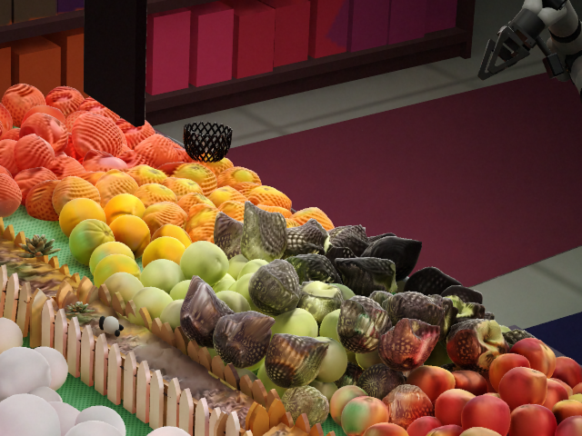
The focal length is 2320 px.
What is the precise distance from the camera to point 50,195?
4.344 meters

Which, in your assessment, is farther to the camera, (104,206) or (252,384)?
(104,206)

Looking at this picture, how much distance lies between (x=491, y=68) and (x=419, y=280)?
1.607ft

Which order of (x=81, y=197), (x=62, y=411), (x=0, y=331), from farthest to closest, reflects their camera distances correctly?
1. (x=81, y=197)
2. (x=0, y=331)
3. (x=62, y=411)

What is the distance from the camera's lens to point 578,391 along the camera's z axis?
3806mm

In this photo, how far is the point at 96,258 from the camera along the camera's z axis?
4103 mm

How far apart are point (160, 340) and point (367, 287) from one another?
1.401 ft

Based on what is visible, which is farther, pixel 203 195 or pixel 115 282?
pixel 203 195

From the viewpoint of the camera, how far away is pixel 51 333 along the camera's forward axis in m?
3.796

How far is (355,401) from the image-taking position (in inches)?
142.54

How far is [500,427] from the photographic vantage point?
351.1 centimetres

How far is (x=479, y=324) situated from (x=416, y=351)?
0.151 m

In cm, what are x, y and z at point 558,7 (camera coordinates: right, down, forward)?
(51.0, -40.1, 440.9)

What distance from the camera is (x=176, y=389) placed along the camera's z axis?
3.557 metres

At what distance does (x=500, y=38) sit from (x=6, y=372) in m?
1.248

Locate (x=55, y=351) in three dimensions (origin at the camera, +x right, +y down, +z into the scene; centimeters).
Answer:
(-37.8, 21.5, 371.0)

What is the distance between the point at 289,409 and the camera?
3624mm

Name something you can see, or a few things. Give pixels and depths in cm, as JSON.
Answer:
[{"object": "dark speckled fruit", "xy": [275, 296], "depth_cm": 376.7}]
